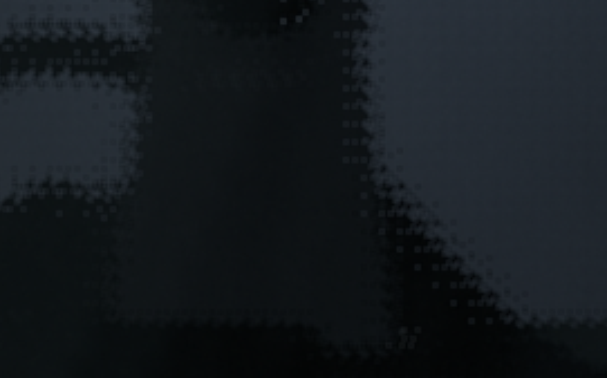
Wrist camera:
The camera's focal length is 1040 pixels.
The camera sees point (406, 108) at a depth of 0.08 m.
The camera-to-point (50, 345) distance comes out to 0.08 m.
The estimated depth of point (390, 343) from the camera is 0.08 m.
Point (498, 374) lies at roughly 0.08 m from the camera.
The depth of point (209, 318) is 0.08 m.
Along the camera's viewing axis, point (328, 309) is 0.08 m out.
